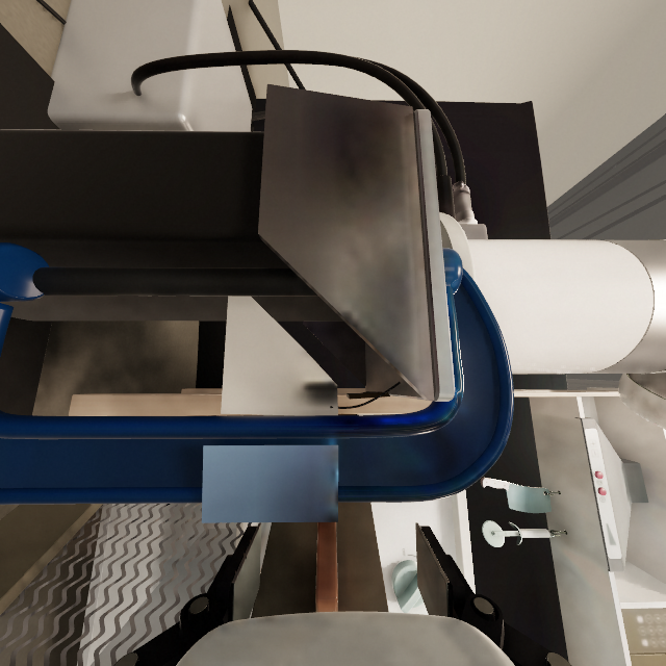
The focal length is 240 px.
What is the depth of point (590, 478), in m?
0.44
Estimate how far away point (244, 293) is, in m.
0.12
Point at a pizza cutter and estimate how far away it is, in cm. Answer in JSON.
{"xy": [493, 529], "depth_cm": 49.1}
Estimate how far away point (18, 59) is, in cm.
24.8
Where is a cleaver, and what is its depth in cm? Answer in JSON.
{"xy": [515, 500], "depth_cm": 49.8}
